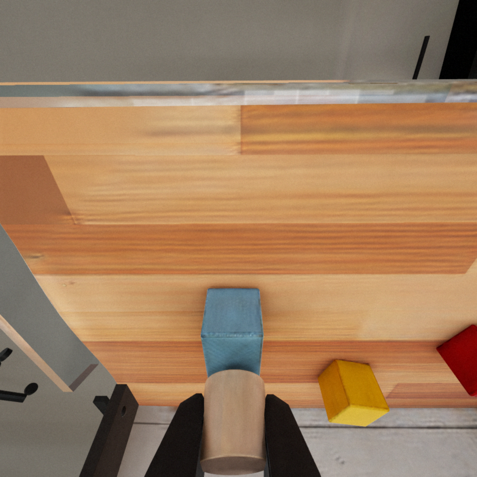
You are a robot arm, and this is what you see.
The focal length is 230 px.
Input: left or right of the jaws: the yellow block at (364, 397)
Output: right
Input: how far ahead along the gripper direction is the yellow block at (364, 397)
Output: about 3.6cm
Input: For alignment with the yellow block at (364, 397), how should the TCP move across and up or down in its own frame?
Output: 8.4cm right, then 2.9cm down
